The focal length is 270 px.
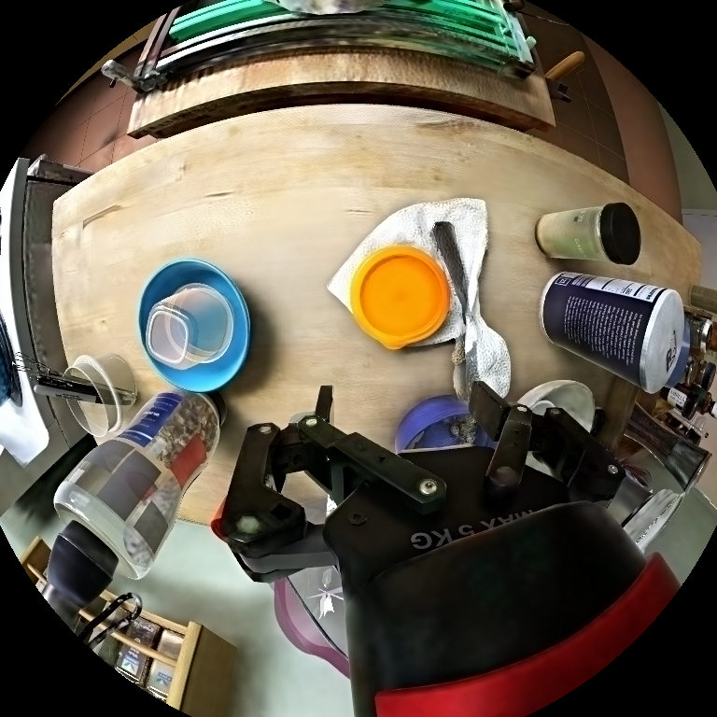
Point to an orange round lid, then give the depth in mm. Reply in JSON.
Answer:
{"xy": [389, 300], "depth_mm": 208}

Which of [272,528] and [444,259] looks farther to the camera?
[444,259]

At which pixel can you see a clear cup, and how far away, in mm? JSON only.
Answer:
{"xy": [180, 339], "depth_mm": 170}

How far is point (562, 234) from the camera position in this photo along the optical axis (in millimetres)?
175

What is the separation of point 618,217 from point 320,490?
1.333 ft

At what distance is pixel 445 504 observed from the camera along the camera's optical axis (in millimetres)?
70

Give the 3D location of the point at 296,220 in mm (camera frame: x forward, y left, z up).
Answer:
(210, 53, 119)

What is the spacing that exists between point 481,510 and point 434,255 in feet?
0.672

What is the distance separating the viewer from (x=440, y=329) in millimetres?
236

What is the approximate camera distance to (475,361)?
0.229 metres

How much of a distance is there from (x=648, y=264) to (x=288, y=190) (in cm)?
49.8

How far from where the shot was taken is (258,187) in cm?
19.7

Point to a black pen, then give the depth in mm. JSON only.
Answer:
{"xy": [76, 386], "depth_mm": 184}

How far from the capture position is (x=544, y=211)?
0.209 metres

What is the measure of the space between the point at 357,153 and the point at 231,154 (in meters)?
0.117

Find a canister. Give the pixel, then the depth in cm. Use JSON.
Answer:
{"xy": [591, 313], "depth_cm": 16.8}

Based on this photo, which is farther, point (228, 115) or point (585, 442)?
point (228, 115)

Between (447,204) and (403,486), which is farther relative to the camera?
(447,204)

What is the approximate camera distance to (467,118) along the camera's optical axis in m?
0.177

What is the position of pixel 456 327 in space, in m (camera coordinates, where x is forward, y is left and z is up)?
(0.235, -0.089, 0.028)

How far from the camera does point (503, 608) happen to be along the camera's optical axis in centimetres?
2.3
